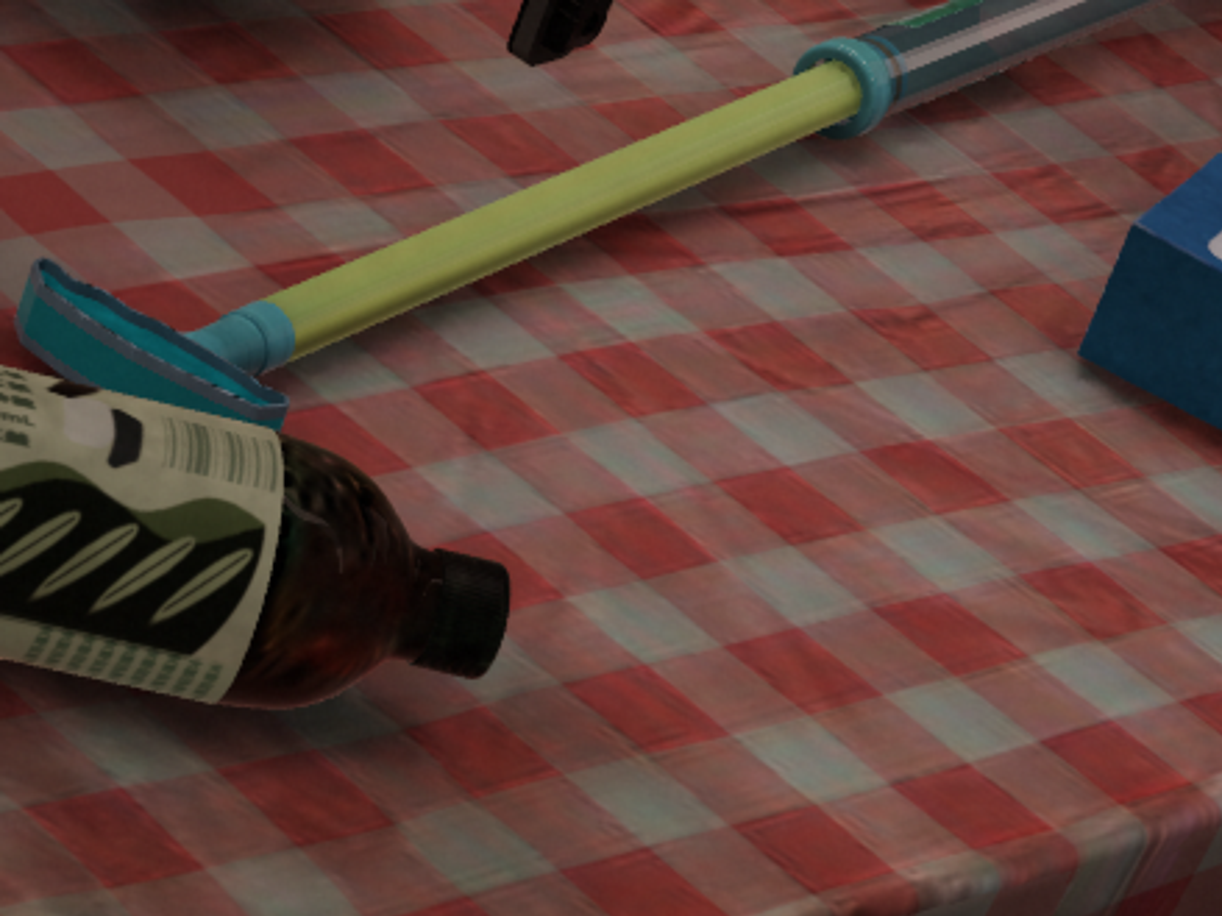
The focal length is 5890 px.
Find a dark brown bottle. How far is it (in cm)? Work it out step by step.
Pixel: (171, 591)
Endpoints: (174, 695), (233, 420)
Apparent span = √((233 − 174)² + (695 − 420)²) = 281 px
Real span ≈ 6.5 cm
Distance from the camera = focal length × real span / apparent span = 5890 × 6.5 / 281 = 136.2 cm
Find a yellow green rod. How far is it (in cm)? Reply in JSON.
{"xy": [597, 190], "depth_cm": 165.1}
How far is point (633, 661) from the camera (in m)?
1.48
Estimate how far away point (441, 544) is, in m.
1.49
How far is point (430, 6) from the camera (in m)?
1.77
